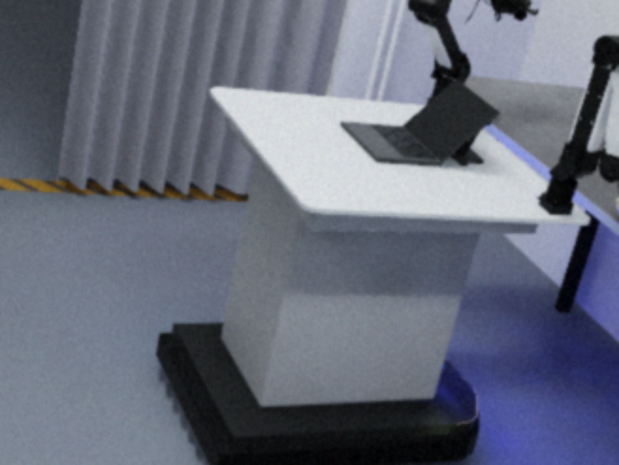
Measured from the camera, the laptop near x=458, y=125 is 2.95 meters away.
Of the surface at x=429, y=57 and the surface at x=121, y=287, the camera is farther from the surface at x=429, y=57.
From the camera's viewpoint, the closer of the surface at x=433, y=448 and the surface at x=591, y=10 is the surface at x=433, y=448.
